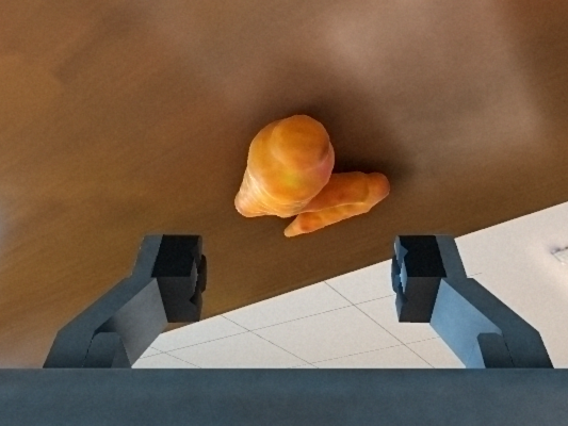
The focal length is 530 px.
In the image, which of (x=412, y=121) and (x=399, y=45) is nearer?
(x=399, y=45)

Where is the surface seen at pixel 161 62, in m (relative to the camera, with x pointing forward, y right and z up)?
(0.154, -0.036, 0.044)

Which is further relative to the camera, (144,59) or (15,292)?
(15,292)

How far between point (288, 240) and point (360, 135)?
0.072 m

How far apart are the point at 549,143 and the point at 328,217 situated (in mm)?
82

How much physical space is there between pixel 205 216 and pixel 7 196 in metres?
0.077

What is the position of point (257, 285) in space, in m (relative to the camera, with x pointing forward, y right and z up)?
(0.272, -0.014, -0.038)

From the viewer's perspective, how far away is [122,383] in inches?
3.76

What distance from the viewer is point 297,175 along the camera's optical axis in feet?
0.516

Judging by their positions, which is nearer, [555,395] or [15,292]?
[555,395]

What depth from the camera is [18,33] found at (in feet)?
0.483

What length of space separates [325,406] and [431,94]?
0.352ft

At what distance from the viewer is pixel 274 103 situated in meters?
0.167

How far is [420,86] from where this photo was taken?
159 mm

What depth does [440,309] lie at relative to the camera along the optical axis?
12.9cm

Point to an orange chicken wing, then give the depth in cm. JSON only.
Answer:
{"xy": [291, 180], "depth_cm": 15.8}

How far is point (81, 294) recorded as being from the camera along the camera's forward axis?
0.928ft

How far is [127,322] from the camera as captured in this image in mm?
123
